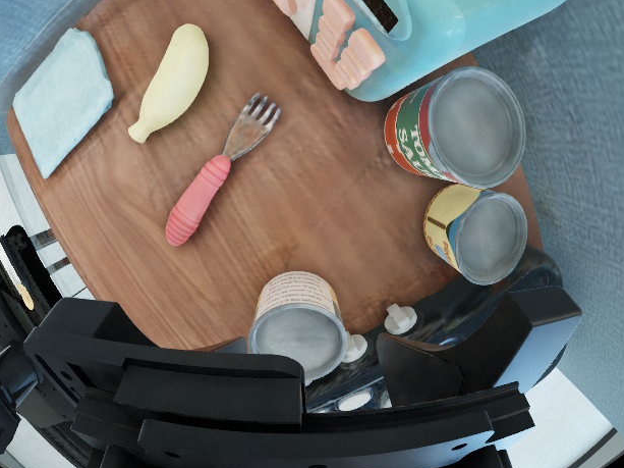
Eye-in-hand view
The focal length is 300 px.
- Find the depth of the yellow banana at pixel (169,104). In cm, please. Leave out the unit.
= 17.4
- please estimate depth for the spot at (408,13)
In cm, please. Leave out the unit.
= 6.7
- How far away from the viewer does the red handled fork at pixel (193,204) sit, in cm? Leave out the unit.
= 20.1
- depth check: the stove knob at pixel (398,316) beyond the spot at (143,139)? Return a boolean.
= True
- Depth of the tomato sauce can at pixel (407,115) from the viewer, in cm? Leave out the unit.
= 15.9
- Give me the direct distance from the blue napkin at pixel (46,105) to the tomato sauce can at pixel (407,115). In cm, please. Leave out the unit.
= 30.1
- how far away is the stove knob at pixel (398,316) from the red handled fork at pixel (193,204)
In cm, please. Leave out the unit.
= 17.6
